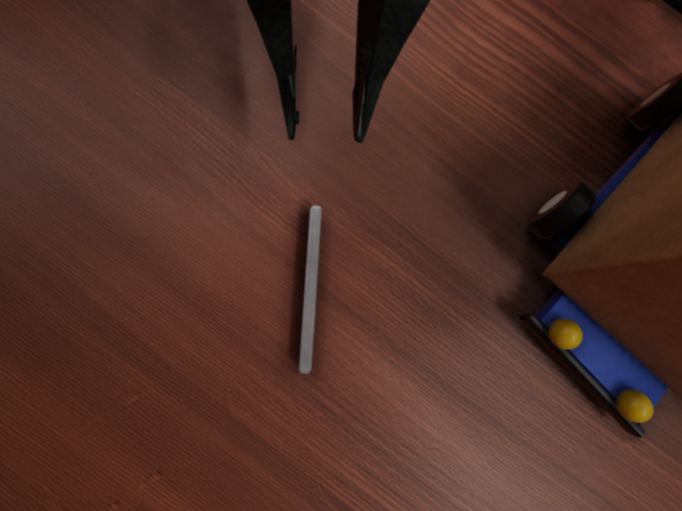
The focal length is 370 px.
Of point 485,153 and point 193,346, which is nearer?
point 193,346

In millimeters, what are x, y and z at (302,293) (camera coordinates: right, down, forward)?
(-26, 26, 268)

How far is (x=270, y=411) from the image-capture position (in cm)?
25.7

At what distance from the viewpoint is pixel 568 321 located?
0.774ft

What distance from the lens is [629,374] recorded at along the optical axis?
24.4 cm

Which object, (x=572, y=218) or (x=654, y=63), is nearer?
(x=572, y=218)

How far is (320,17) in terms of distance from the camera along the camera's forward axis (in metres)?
0.297

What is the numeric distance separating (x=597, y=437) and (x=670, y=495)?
6.7cm

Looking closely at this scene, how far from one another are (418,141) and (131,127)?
21.2cm

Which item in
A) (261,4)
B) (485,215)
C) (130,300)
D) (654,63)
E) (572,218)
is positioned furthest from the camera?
(654,63)

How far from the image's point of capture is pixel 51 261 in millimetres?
262

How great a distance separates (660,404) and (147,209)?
0.402 m

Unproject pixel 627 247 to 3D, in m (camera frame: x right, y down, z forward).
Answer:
(0.151, -0.004, 0.185)

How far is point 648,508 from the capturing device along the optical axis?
260 millimetres

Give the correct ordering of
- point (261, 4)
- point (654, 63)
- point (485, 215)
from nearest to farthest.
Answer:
point (261, 4)
point (485, 215)
point (654, 63)

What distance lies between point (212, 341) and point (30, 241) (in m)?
0.137

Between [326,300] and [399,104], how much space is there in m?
0.165

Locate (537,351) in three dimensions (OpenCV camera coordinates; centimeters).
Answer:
(14.7, 7.1, 27.1)

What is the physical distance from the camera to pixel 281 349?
262mm

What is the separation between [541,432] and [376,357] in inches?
5.12

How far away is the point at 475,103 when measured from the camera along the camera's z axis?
294mm

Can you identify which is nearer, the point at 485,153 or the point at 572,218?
the point at 572,218

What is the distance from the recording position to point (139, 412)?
25.3 centimetres
